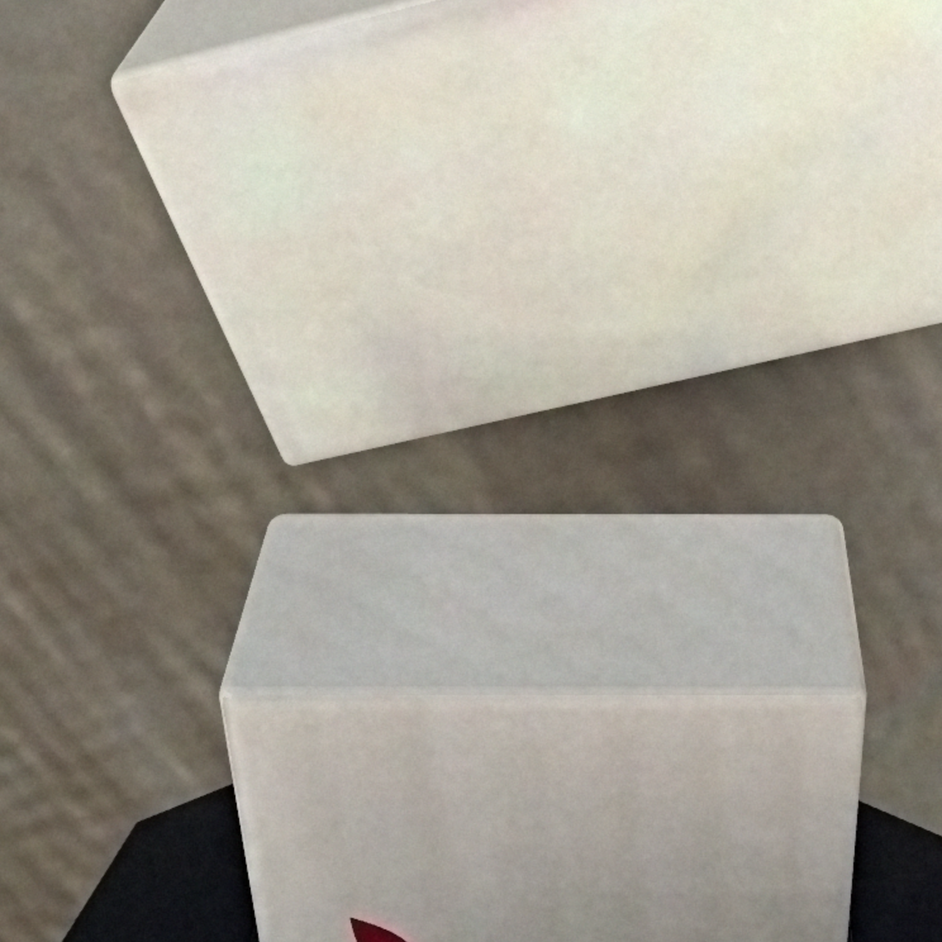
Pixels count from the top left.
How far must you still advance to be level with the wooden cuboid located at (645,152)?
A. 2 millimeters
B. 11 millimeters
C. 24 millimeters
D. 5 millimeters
C
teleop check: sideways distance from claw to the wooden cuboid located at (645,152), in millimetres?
Right: 4 millimeters.
